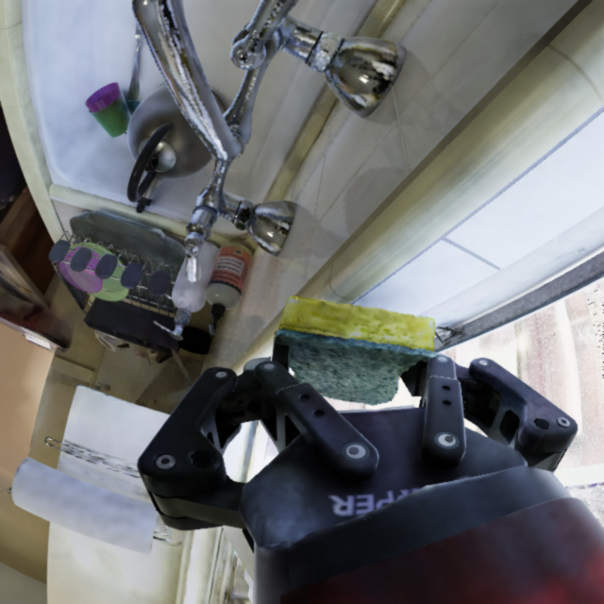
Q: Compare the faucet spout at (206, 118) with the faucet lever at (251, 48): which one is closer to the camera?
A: It's the faucet lever.
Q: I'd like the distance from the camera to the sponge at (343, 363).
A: Roughly 15.0 centimetres.
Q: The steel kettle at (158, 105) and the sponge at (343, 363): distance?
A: That's roughly 50.7 centimetres.
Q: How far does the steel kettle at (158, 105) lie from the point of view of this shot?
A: Maybe 40.0 centimetres.
